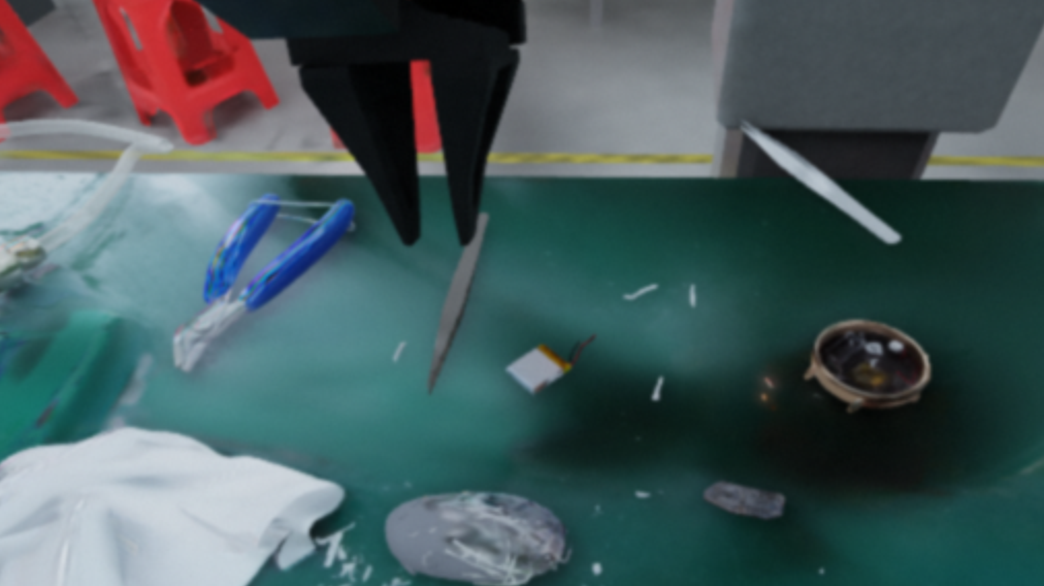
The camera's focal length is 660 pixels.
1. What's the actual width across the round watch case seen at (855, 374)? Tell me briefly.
It's about 1.8 inches across.
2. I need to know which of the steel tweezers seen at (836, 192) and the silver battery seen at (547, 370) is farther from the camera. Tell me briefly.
The farther one is the steel tweezers.
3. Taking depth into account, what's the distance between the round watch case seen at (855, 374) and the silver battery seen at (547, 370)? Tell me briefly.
That's roughly 5.0 inches.
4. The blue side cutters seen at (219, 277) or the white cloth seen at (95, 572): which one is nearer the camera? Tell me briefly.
The white cloth is nearer.
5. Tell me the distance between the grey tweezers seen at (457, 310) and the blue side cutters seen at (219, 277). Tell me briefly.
~4.9 inches
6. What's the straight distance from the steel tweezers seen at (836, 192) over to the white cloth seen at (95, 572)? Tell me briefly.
The distance is about 14.9 inches.
